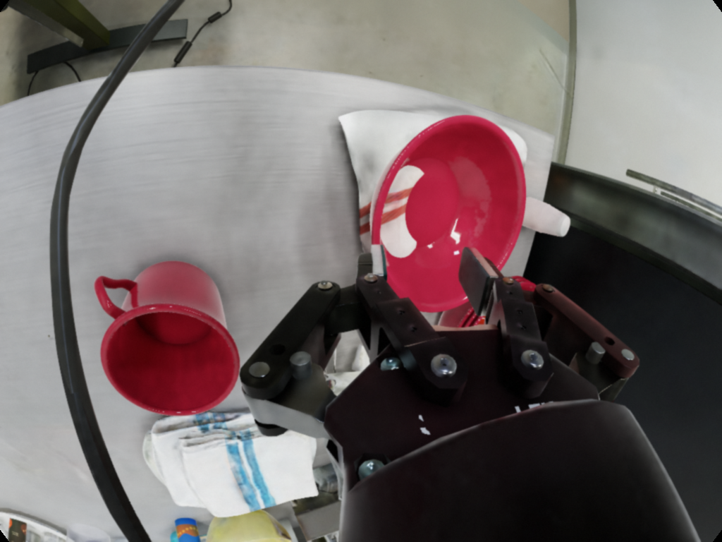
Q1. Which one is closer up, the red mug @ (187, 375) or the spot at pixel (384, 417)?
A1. The spot at pixel (384, 417) is nearer the lens.

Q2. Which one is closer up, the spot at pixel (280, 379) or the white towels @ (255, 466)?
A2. The spot at pixel (280, 379) is nearer the lens.

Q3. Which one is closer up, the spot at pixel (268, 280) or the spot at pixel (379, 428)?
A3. The spot at pixel (379, 428) is nearer the lens.

